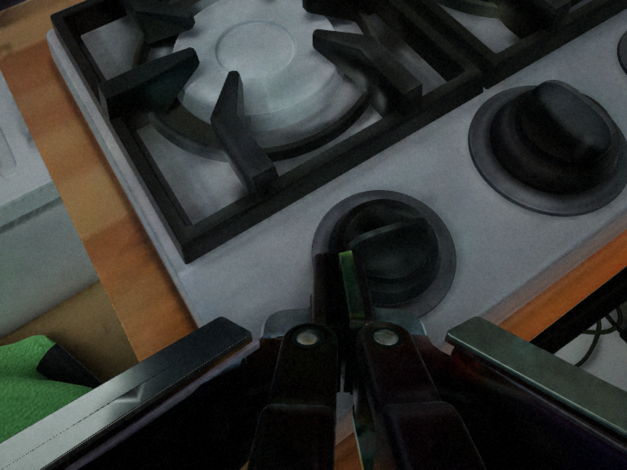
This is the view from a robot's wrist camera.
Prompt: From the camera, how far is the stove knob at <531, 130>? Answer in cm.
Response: 14.9cm.

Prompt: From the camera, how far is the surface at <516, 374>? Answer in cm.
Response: 7.3cm.

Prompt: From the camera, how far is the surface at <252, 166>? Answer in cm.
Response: 14.1cm.

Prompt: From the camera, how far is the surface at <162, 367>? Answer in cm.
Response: 7.4cm.

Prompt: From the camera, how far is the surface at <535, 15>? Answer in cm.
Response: 17.7cm.

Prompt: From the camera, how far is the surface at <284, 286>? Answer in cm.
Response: 14.4cm.

